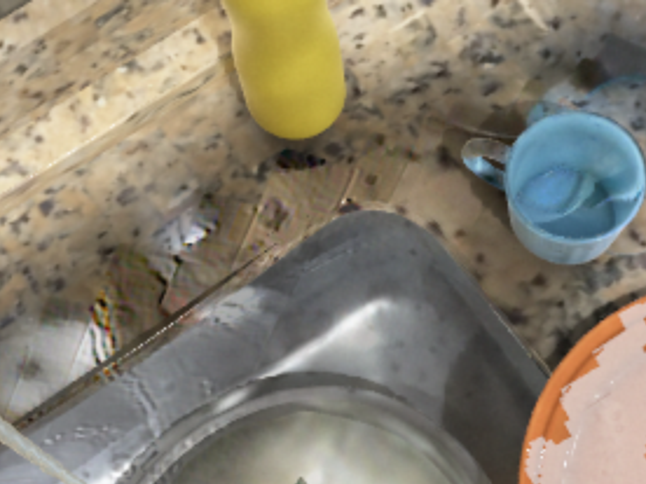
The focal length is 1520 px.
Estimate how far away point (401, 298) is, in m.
1.044
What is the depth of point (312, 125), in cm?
89.1
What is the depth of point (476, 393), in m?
1.031
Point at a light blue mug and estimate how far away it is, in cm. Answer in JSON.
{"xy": [588, 167], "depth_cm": 89.3}
